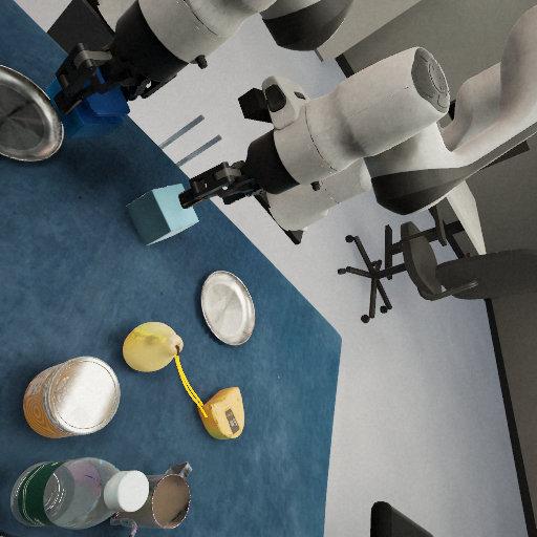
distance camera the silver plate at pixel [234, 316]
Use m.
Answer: 0.796 m
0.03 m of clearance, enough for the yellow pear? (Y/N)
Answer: N
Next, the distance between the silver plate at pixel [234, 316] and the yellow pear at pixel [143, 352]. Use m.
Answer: 0.256 m
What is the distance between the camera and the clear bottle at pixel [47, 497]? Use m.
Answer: 0.393 m
